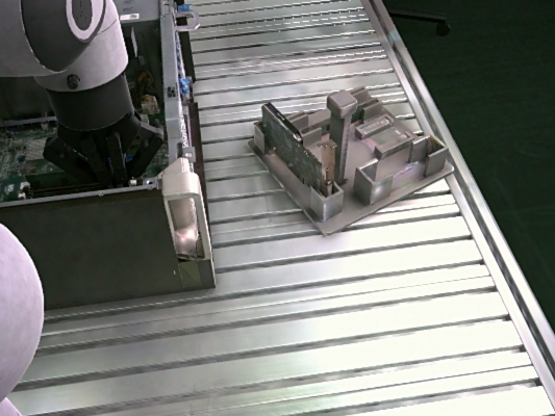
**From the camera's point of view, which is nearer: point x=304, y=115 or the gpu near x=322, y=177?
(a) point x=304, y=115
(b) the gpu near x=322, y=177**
b

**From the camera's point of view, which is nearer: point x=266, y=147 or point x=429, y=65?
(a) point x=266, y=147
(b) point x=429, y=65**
a

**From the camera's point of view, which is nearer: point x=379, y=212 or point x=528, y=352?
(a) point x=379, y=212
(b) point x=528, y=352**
b

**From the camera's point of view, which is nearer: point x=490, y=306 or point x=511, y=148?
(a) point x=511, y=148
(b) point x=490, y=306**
b

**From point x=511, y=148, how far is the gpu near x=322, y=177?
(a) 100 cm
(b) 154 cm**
b

